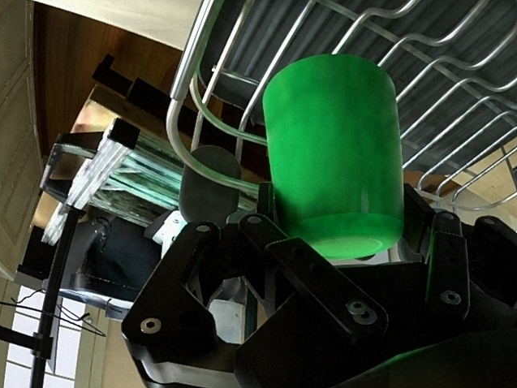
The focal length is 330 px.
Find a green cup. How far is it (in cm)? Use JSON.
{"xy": [346, 196], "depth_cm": 12.3}
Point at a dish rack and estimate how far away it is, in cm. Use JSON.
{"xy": [204, 187], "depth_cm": 19.9}
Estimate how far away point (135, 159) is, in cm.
44.4
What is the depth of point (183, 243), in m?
0.10
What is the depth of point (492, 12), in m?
0.17
